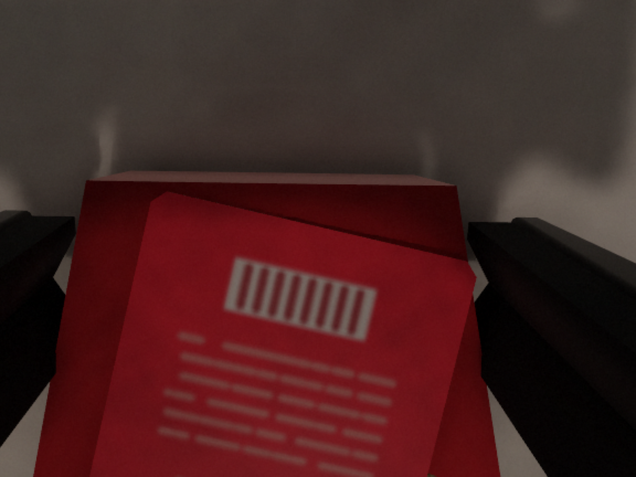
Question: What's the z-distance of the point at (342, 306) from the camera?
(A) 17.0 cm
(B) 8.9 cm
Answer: B

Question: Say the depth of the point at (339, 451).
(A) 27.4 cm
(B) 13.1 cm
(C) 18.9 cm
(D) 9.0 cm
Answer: D

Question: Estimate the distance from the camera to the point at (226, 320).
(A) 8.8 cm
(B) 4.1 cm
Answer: A

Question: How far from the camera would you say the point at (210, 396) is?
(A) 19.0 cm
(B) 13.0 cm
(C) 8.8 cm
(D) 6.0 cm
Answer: C

